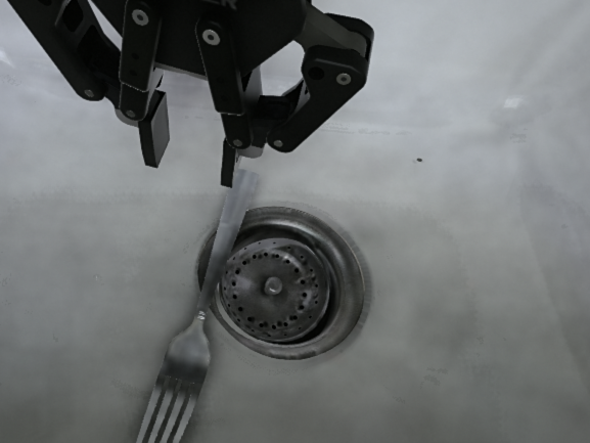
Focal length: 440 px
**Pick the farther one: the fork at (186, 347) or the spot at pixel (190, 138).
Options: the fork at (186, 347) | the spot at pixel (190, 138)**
the spot at pixel (190, 138)

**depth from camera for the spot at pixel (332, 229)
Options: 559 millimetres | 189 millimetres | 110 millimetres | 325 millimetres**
325 millimetres

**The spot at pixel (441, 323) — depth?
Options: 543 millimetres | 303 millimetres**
303 millimetres

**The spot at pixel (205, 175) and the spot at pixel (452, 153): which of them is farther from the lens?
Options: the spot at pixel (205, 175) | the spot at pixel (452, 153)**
the spot at pixel (452, 153)

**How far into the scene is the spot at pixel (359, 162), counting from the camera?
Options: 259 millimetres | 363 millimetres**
363 millimetres

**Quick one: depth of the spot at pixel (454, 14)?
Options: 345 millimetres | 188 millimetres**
345 millimetres

